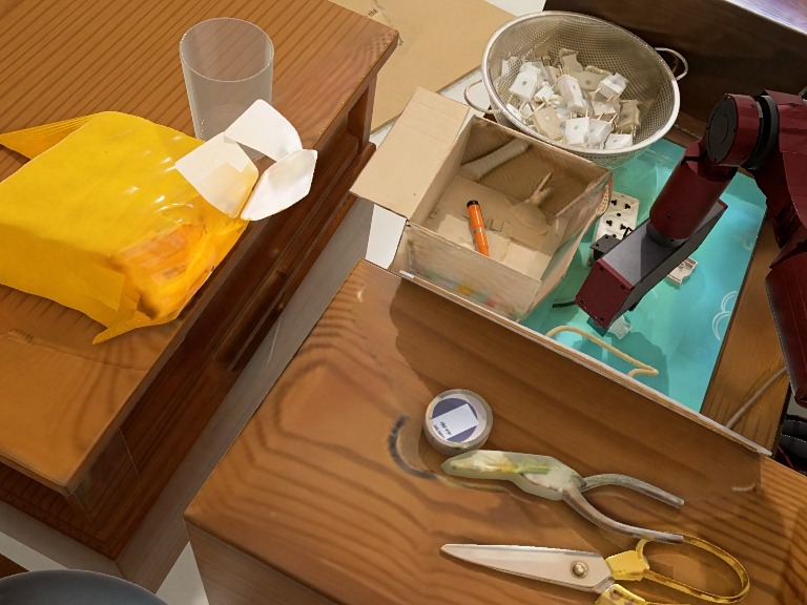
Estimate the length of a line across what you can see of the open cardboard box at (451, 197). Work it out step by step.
Actual span ~ 24.9 cm
Endpoints: (368, 160), (574, 253)
Span in pixels = sqrt((574 - 368)**2 + (253 - 160)**2) = 226 px
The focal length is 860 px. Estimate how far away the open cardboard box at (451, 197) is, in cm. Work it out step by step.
Distance from the camera = focal length * actual span / span in pixels = 860 * 24.9 / 226 = 94.8 cm
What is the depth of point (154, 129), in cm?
72.8
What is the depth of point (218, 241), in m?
0.715
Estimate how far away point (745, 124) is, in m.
0.673
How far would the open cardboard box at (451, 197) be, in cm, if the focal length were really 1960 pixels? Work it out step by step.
Distance from the camera = focal length * actual span / span in pixels = 1960 * 24.9 / 226 = 215.9 cm
